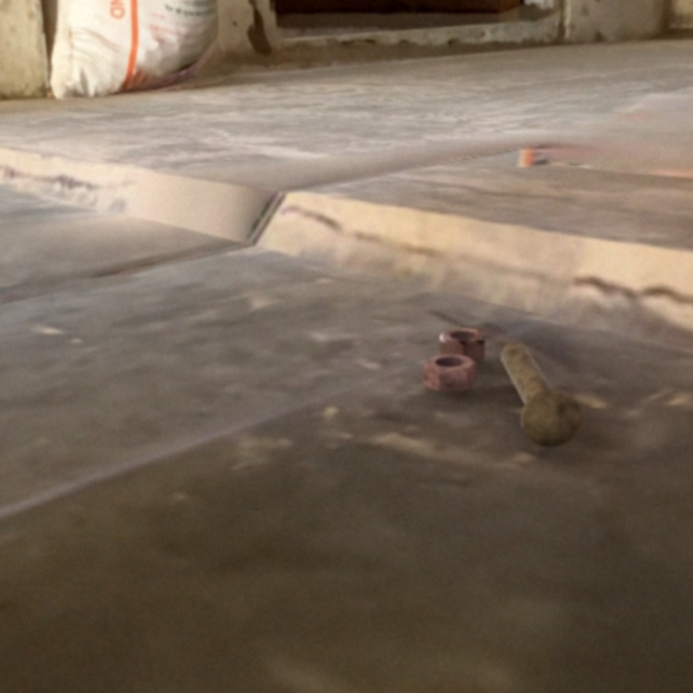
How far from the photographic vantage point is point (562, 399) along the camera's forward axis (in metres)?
0.28

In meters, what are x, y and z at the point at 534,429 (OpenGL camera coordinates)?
(0.054, -0.024, -0.278)

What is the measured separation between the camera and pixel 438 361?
13.13 inches

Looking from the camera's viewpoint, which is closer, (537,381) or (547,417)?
(547,417)

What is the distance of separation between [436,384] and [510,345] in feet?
0.10

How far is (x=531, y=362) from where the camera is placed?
12.43 inches

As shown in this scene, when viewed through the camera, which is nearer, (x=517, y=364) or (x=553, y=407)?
(x=553, y=407)

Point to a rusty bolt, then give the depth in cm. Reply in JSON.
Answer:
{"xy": [548, 410], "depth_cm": 27.6}

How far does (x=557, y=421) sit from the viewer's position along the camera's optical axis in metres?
0.28

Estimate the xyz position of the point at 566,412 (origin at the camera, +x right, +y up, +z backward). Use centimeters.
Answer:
(6.3, -1.9, -27.6)

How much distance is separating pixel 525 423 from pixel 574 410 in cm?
1.4

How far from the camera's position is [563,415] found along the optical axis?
0.907 ft

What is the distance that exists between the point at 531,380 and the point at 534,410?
0.02 meters

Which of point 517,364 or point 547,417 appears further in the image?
point 517,364

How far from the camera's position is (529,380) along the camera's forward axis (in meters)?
0.30

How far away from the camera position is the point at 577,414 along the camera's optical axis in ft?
0.91

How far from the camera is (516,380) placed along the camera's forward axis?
1.016 feet
